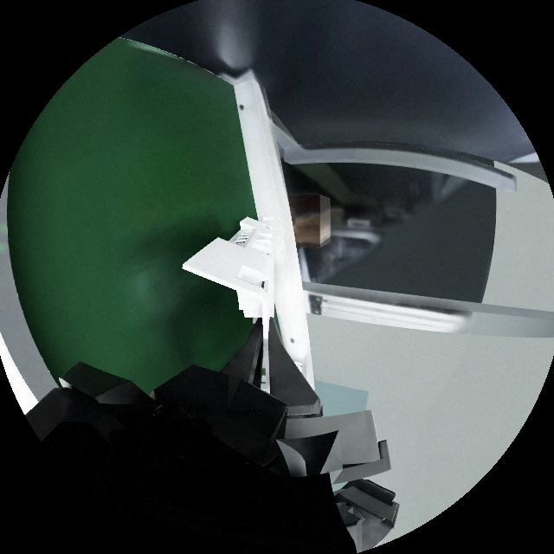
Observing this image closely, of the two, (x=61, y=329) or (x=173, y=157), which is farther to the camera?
(x=173, y=157)

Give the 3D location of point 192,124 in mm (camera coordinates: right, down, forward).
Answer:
(-115, -208, 196)

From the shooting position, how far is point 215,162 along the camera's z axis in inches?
9.51

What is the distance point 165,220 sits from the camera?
18.1cm

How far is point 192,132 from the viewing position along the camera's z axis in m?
0.199

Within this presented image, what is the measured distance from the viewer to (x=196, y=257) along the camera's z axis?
0.339 feet

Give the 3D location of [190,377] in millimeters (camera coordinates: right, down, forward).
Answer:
(-9, 11, 18)

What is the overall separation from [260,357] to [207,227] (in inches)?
6.98

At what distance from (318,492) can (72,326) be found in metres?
0.187

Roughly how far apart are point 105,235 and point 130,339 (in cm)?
9.7

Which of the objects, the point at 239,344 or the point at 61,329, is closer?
the point at 61,329

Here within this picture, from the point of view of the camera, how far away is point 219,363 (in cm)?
23.9

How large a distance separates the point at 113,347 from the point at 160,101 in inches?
11.01

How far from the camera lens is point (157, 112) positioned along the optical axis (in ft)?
0.485

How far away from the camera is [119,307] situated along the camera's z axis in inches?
5.31

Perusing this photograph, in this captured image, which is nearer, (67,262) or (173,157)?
(67,262)

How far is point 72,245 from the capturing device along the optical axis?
0.096 metres

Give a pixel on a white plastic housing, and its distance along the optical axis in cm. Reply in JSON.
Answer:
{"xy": [255, 258], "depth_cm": 14.2}
